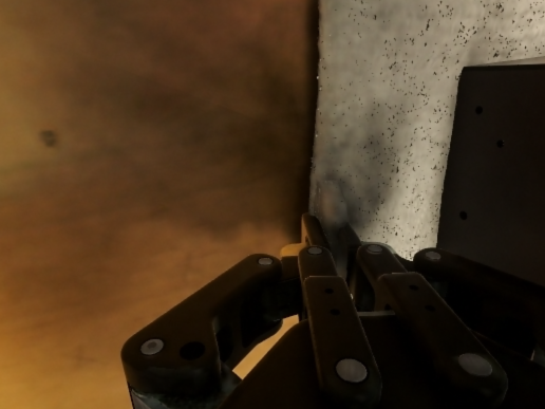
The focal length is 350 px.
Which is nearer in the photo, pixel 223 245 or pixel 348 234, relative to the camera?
pixel 348 234

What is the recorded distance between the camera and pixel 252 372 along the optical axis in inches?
3.00

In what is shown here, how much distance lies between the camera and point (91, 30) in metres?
0.12

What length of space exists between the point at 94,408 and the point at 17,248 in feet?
0.31

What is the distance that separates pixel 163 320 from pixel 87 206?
7.4 centimetres

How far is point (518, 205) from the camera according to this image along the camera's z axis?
143 millimetres

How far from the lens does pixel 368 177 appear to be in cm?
15.7

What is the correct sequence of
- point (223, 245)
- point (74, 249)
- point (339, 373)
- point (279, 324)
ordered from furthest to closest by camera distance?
point (223, 245) > point (74, 249) > point (279, 324) > point (339, 373)

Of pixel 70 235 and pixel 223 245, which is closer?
pixel 70 235

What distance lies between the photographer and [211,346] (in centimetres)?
7.9

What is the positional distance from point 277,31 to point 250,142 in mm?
44

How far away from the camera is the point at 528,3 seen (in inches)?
6.10

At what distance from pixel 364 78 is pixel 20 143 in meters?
0.13

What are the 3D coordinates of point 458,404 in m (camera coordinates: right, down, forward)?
(0.037, 0.039, 0.067)

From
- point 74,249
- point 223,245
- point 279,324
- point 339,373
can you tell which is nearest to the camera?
point 339,373

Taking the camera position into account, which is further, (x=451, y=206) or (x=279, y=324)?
(x=451, y=206)

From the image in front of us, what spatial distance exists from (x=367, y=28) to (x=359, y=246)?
80mm

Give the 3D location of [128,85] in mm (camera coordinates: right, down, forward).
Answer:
(-53, -44, 129)

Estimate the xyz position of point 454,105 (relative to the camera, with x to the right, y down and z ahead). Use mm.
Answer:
(83, -45, 163)

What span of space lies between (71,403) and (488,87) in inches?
9.37

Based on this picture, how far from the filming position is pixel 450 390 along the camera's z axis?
6.7cm

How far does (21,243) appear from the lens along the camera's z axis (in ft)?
0.44

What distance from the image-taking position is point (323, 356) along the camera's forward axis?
0.07 metres
